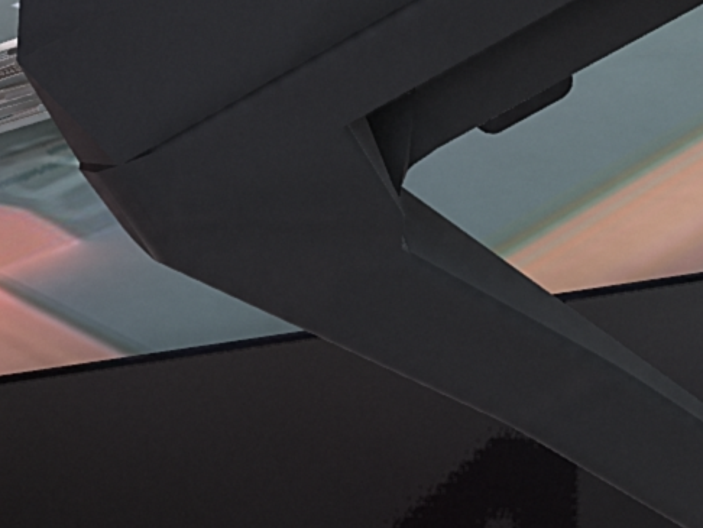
**The point at [318, 514] — depth?
Options: 0.095 meters | 0.205 meters | 0.442 meters | 0.044 meters**
0.205 meters

**How far does the point at [87, 93] lie from the point of view of this shot?
Options: 0.097 meters | 0.046 meters | 0.206 meters**
0.097 meters

**In the actual world, the point at [318, 514] is how far from the point at [392, 159]?
Options: 0.104 meters | 0.187 meters**
0.104 meters

